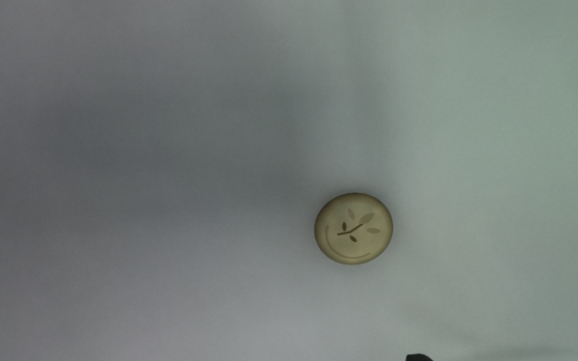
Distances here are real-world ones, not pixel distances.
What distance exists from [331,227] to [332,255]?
10 millimetres

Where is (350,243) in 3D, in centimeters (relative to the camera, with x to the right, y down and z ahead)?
(1.9, 2.0, 22.7)

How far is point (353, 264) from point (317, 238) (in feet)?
0.050

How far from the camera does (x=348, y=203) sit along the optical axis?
223 mm

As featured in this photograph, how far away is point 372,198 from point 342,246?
0.060ft

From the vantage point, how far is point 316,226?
0.227 meters

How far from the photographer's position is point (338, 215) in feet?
0.735

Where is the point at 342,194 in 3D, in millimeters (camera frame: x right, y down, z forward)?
(17, 4, 224)

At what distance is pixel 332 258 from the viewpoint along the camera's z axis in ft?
0.756

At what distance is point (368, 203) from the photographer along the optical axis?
0.223 metres

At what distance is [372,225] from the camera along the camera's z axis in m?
0.225

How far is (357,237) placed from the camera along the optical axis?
22.7cm

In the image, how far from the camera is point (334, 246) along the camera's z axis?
0.747 ft

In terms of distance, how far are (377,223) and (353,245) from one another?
0.010m

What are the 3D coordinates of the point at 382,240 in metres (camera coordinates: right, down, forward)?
(0.029, 0.019, 0.228)

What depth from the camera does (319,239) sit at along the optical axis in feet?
0.747

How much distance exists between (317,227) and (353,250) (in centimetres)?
1.4
